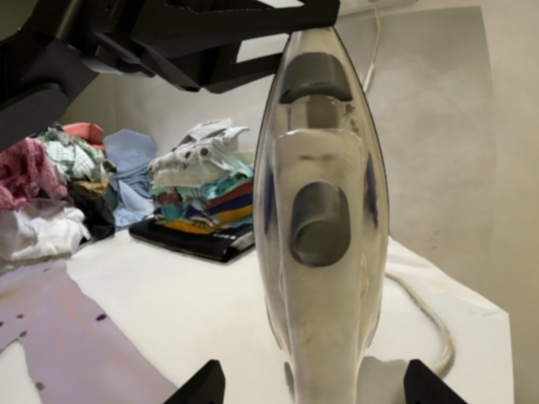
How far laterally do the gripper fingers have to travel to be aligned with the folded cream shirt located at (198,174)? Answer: 198 millimetres to the left
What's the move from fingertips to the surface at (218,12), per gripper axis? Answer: 40 millimetres to the left, 126 millimetres up and 56 millimetres forward
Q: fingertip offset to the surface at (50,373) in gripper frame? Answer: 251 millimetres to the left, 128 millimetres down and 27 millimetres forward
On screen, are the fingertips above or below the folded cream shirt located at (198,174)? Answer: below
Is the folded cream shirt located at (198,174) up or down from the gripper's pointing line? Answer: down
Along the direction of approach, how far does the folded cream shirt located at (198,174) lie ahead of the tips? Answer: roughly 395 millimetres
